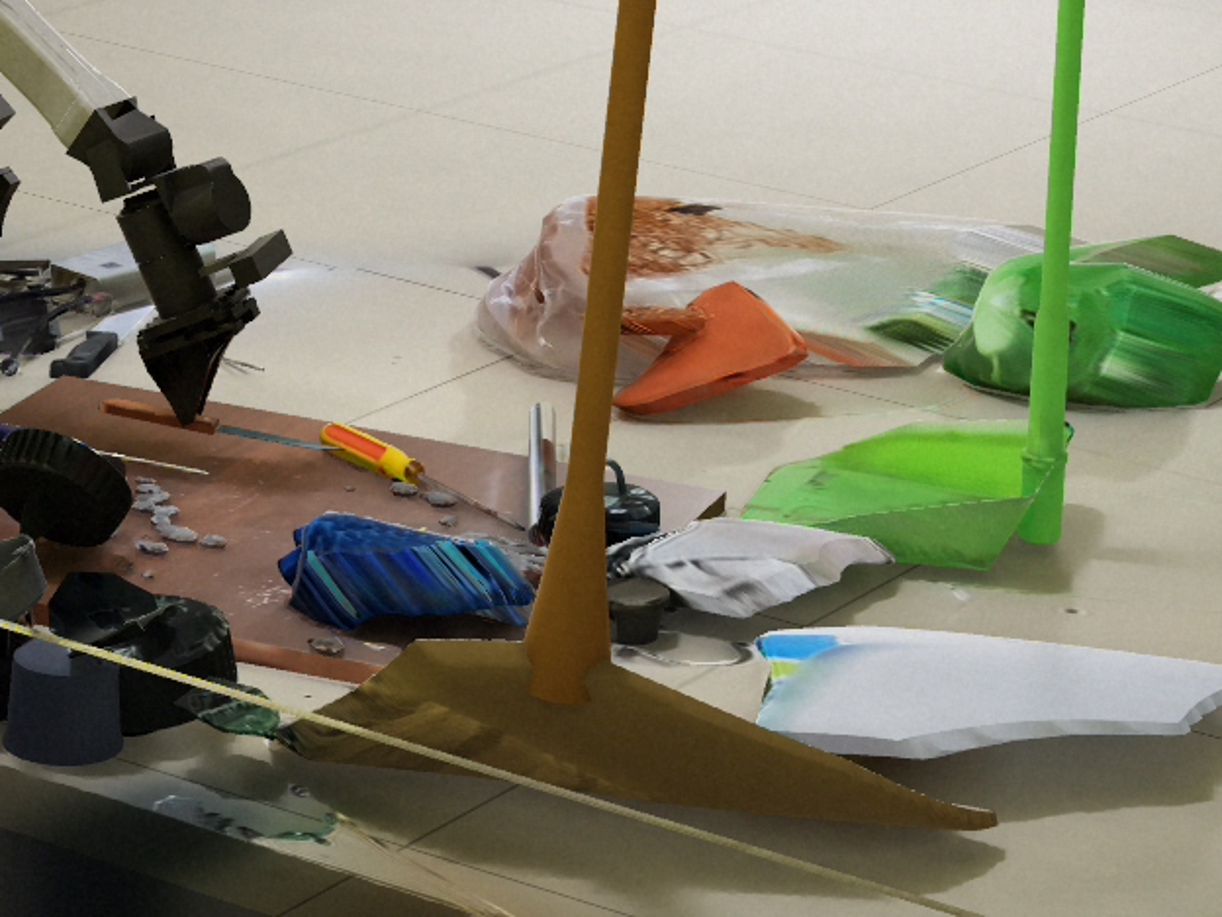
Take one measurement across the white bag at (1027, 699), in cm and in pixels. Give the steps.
Physical size: about 36.6 cm
Endpoints: (766, 684), (1209, 711)
Size in pixels = sqrt((1209 - 766)^2 + (711 - 684)^2) = 444 px
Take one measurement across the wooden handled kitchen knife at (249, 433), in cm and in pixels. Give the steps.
Physical size: about 22.3 cm
Endpoints: (100, 402), (331, 450)
Size in pixels = sqrt((331 - 100)^2 + (450 - 402)^2) = 236 px
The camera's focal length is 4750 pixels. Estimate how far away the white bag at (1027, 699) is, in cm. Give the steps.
Depth = focal length * physical size / size in pixels = 4750 * 36.6 / 444 = 391.6 cm
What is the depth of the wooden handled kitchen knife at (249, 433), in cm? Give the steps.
Depth = focal length * physical size / size in pixels = 4750 * 22.3 / 236 = 448.8 cm
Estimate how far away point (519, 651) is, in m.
3.638
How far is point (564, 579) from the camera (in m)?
3.595
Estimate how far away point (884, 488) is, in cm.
454.9
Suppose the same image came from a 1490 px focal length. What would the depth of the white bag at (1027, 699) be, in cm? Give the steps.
Depth = focal length * physical size / size in pixels = 1490 * 36.6 / 444 = 122.8 cm
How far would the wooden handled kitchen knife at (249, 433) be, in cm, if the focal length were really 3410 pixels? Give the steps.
Depth = focal length * physical size / size in pixels = 3410 * 22.3 / 236 = 322.2 cm
